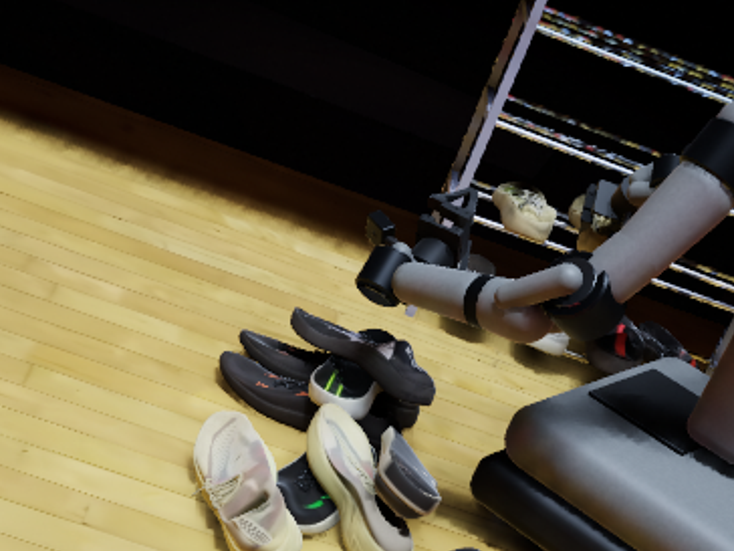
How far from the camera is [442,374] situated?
2.33 metres

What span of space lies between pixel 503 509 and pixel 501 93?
74.4 centimetres

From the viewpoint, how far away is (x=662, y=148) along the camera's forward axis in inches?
167.94

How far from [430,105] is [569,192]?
0.45 metres

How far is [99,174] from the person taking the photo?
2553 millimetres

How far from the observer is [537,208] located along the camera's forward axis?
8.052 ft

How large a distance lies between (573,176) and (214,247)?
142.8 cm

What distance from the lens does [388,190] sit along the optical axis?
303.9 centimetres

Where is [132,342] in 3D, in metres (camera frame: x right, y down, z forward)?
(-0.323, 0.091, 2.049)

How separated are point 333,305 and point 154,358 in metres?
0.46

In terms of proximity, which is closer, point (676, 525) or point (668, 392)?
point (676, 525)

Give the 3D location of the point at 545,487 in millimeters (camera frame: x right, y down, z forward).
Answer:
(223, 265, 1867)

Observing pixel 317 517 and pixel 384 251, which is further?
pixel 384 251

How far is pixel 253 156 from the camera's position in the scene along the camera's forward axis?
2.93m

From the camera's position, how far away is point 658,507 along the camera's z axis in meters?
1.77

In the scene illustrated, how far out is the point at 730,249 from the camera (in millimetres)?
3580
